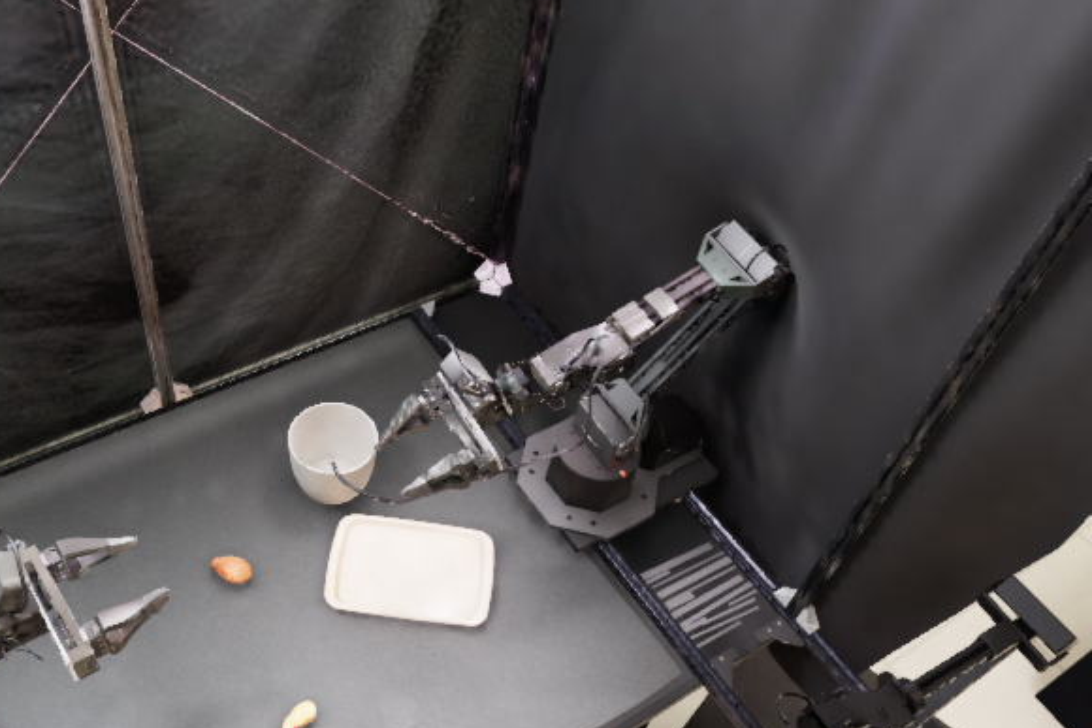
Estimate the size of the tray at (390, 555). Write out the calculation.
True size: about 22.6 cm
Opposite edges: (329, 558), (492, 581)
Size in pixels = sqrt((492 - 329)^2 + (581 - 558)^2) = 165 px
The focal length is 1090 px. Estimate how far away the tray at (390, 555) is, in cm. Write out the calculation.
Depth = focal length * true size / size in pixels = 1090 * 22.6 / 165 = 149.3 cm
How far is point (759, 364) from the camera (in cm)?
148.4
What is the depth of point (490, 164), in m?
1.674
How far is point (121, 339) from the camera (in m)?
1.495
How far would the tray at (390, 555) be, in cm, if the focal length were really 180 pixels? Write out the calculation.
Depth = focal length * true size / size in pixels = 180 * 22.6 / 165 = 24.7 cm
